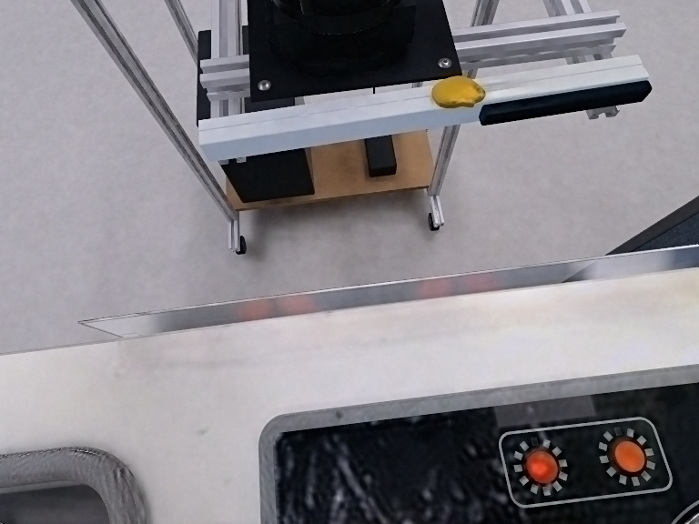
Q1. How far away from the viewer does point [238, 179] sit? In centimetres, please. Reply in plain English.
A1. 82.3 centimetres, roughly.

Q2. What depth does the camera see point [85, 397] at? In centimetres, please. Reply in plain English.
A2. 20.1 centimetres.

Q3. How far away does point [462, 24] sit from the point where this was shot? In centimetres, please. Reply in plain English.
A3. Somewhere near 118.2 centimetres.

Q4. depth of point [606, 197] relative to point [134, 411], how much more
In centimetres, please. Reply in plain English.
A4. Around 77.6 centimetres deeper.

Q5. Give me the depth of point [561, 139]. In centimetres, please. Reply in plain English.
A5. I'd say 103.4 centimetres.

